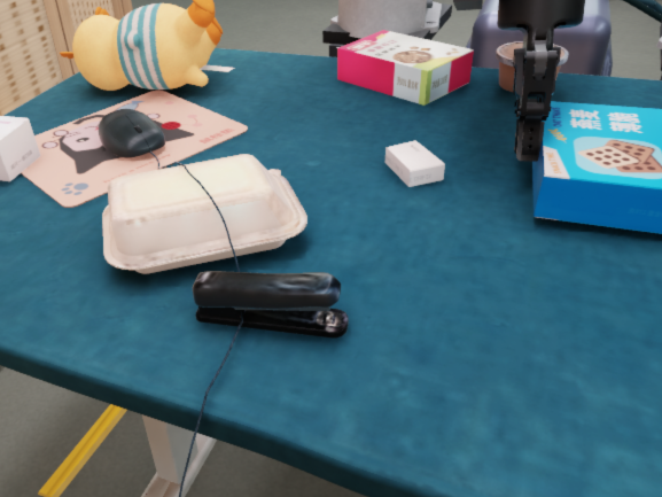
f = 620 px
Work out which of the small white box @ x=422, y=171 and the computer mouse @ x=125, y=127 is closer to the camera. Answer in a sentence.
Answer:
That would be the small white box.
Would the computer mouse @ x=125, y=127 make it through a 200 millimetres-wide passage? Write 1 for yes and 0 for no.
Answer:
1
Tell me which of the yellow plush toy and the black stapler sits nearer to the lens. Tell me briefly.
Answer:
Looks like the black stapler.
